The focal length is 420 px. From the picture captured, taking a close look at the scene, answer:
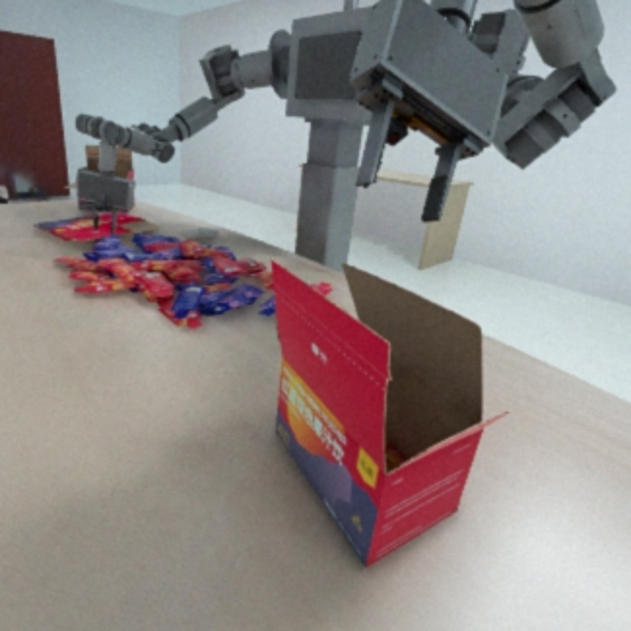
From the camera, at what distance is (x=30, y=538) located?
0.433 metres

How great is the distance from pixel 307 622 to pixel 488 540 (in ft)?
0.788

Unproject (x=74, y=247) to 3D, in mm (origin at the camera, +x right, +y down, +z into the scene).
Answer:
(-826, -234, 1306)

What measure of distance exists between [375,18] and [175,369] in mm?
616

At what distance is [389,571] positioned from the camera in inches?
19.02

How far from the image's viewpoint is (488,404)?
31.35 inches

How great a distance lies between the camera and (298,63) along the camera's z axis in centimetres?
130.5

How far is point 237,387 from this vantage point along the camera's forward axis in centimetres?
73.5

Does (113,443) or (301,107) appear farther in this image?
(301,107)

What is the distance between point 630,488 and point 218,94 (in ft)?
5.196

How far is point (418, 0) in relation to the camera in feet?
1.275

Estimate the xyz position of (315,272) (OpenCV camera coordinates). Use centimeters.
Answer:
(-1.3, -14.1, 133.0)

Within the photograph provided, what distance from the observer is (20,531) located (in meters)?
0.439

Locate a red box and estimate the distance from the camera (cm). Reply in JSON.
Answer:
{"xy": [327, 362], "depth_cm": 45.7}

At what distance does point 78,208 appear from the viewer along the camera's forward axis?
1.805m

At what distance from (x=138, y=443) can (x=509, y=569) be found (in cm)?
47.4

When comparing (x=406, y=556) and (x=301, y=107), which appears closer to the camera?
(x=406, y=556)

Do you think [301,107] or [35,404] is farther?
[301,107]
